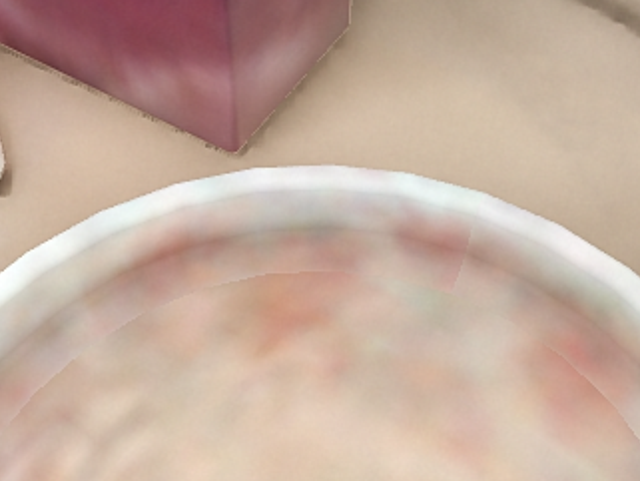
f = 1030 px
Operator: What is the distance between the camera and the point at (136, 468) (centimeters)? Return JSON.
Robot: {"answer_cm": 10.4}
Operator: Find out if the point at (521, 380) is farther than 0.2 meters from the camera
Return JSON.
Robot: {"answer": false}
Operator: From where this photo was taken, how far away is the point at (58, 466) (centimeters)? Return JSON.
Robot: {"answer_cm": 10.4}
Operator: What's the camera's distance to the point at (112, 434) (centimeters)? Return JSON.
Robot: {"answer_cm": 10.7}
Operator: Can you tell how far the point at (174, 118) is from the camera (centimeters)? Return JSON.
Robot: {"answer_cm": 14.5}
